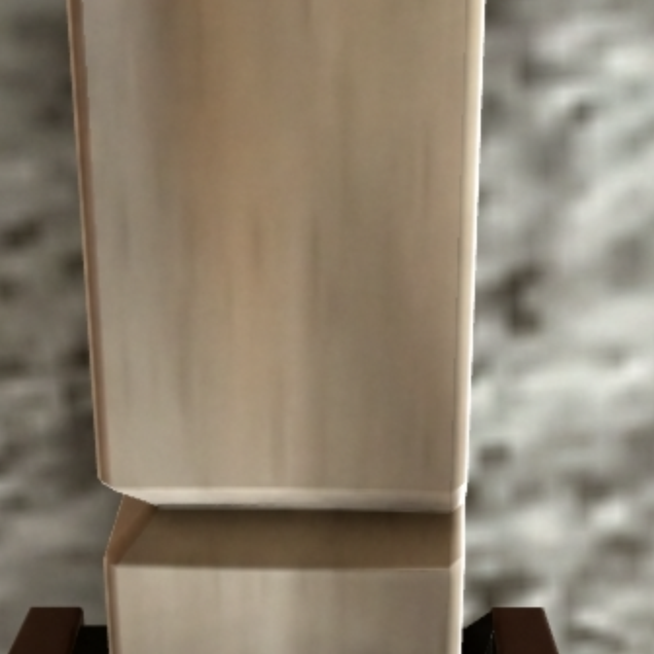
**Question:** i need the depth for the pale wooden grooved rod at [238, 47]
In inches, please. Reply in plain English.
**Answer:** It's roughly 3.9 inches from the lens.

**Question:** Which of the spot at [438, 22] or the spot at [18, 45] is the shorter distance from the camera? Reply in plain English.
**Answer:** The spot at [438, 22] is closer to the camera.

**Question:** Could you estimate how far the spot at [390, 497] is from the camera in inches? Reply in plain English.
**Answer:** Roughly 4.4 inches from the viewpoint.

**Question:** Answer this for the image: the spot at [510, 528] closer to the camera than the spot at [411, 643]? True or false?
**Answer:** false

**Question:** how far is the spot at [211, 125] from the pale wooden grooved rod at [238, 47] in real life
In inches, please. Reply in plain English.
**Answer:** Just about 0.2 inches.

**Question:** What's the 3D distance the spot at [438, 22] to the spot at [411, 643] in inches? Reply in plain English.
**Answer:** Just about 1.7 inches.

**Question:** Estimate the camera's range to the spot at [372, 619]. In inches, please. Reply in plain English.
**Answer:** The depth is 4.5 inches.

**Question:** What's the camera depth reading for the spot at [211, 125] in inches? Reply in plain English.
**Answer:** The camera is 4.0 inches from the spot at [211, 125].

